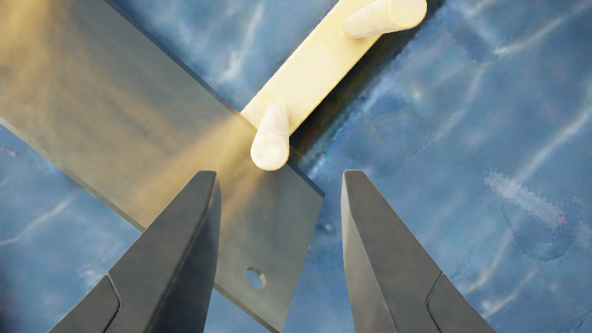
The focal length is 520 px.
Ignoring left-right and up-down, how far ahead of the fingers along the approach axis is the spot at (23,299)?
approximately 0.057 m
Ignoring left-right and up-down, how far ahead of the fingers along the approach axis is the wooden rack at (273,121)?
approximately 0.029 m
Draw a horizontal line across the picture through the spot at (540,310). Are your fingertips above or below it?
above
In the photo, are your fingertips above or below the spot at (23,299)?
above
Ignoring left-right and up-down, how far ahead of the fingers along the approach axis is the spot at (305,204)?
approximately 0.054 m
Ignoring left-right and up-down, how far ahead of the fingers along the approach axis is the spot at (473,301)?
approximately 0.060 m
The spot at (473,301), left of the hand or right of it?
right
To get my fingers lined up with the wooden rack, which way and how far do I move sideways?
left by 0.003 m
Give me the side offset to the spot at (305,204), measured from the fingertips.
right by 0.007 m
